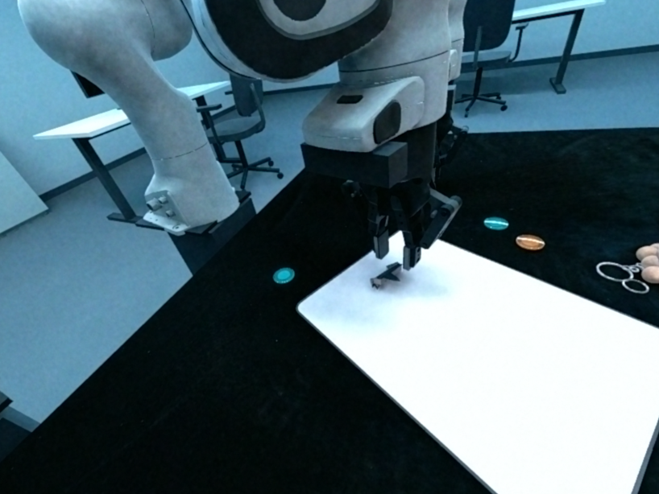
The depth of the white board @ x=433, y=335 is 31.3 centimetres.
Ranking the point at x=594, y=444 and the point at x=234, y=246 by depth, the farther comes out as the point at x=234, y=246.
Straight-line distance, the white board @ x=433, y=335 to the point at x=374, y=419: 10.8 centimetres.
In camera coordinates, the point at x=374, y=419 has a depth of 25.6 centimetres.
The distance from the camera to the point at x=97, y=347 is 129.3 centimetres.
The point at x=304, y=327 lies at roughly 34.5 centimetres from the camera.
The distance from the camera to the point at x=404, y=492 is 21.5 centimetres.
The point at x=608, y=249 appears at a camera distance of 38.2 centimetres.
